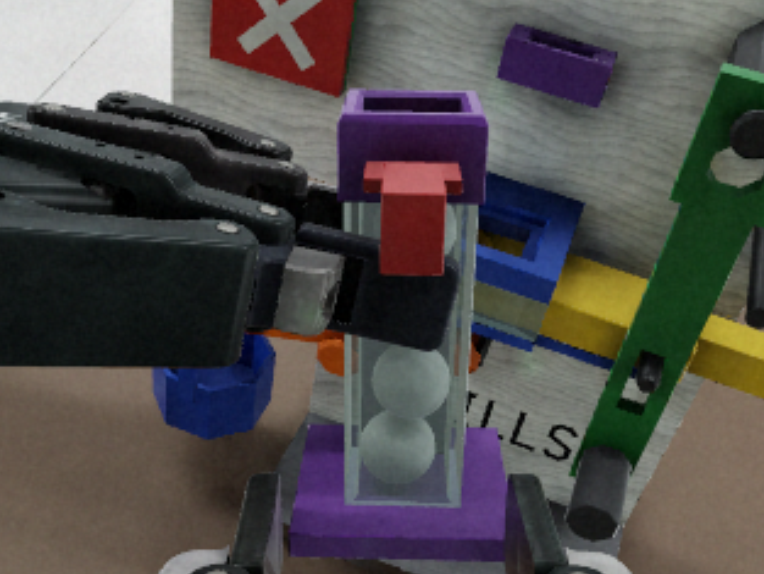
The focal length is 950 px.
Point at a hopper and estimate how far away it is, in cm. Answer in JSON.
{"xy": [416, 189], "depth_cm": 17.7}
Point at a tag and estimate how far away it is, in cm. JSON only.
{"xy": [313, 30], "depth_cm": 40.8}
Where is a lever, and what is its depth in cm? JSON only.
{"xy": [696, 284], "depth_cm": 36.3}
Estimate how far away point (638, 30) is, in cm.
37.9
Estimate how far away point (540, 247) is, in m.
0.403
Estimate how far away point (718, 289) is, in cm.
36.1
